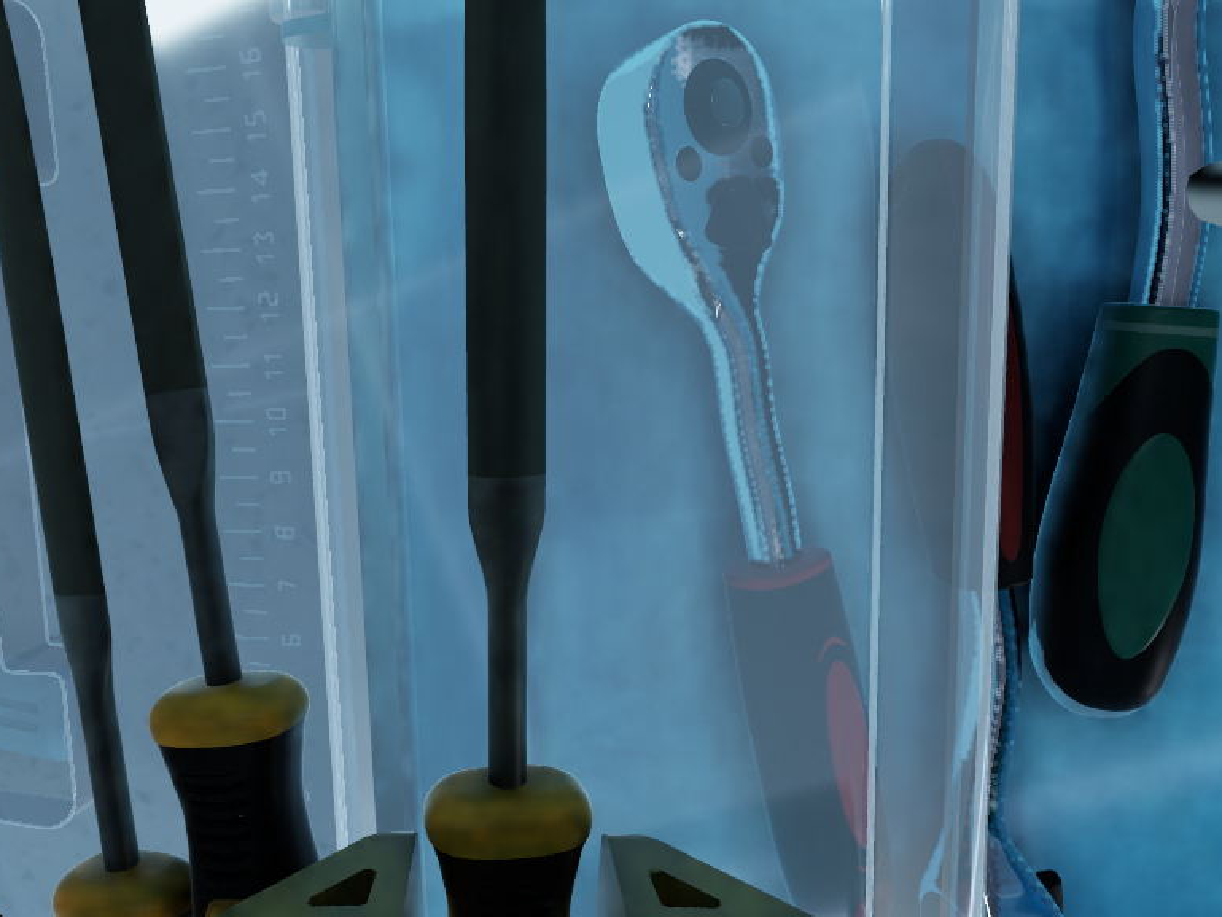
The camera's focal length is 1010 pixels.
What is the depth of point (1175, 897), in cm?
17.4
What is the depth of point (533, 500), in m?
0.099
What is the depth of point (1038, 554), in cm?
15.9
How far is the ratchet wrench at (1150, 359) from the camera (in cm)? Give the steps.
Real size ≈ 9.7 cm
Endpoints: (1091, 716), (1204, 37)
Apparent size = √((1204 - 1091)² + (716 - 37)²) = 688 px
Distance = focal length × real size / apparent size = 1010 × 9.7 / 688 = 14.2 cm
